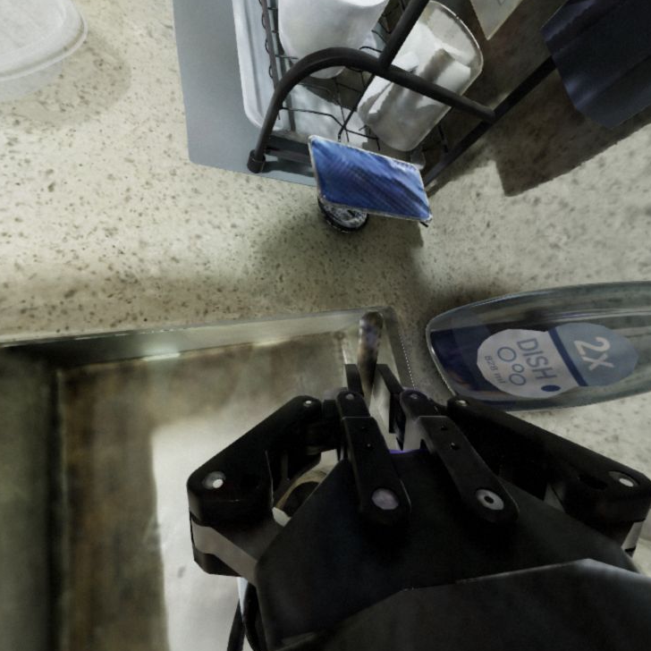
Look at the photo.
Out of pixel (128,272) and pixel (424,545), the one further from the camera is pixel (128,272).
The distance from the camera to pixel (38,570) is 25.3 cm.
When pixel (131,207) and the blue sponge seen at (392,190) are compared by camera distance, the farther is the blue sponge seen at (392,190).
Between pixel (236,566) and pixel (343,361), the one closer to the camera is pixel (236,566).
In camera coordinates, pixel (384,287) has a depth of 37.3 cm.
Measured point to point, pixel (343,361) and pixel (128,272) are 34.3 cm apart.
